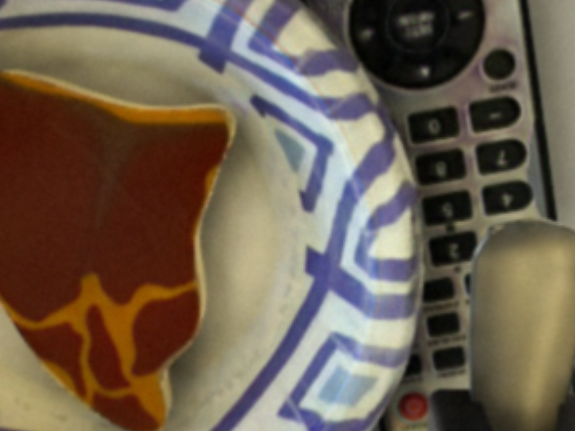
The distance separating the brown toy steak at [74, 210] and the spoon at [554, 268] is roughly 13.3 centimeters.
The estimated depth of the spot at [428, 332] from the camera is 25.1 centimeters.
The vector from the spot at [400, 36] to the spot at [396, 58] has a length of 0.5 centimeters.
Between the spoon at [554, 268] and the spot at [112, 10], the one that lies farther from the camera is the spot at [112, 10].
Between the spot at [400, 36] and the spot at [490, 248], the lens is nearest to the spot at [490, 248].
Between the spot at [386, 306] and the spot at [28, 414], the object deeper in the scene is the spot at [28, 414].
